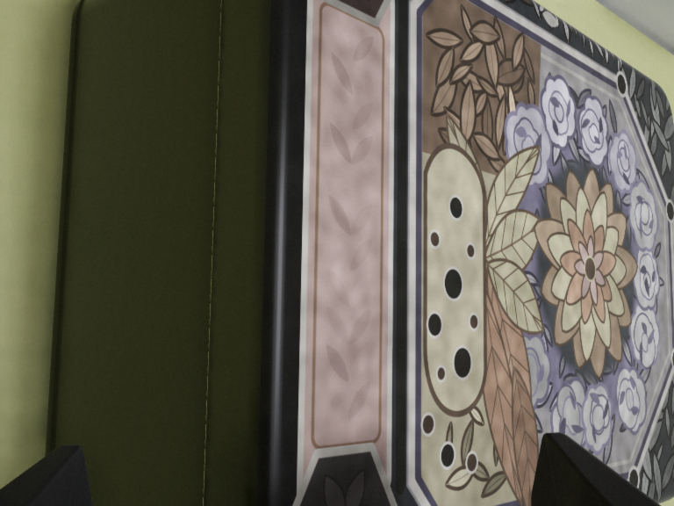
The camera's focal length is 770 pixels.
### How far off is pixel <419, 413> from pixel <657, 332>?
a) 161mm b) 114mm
b) 114mm

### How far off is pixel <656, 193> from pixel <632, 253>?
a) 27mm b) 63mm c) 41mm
a) 27mm

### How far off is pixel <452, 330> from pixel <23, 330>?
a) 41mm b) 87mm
b) 87mm

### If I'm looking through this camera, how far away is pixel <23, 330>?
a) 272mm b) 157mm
b) 157mm

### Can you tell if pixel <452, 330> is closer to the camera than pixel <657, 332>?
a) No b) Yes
b) Yes

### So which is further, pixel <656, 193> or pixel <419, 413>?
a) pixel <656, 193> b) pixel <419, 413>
a) pixel <656, 193>

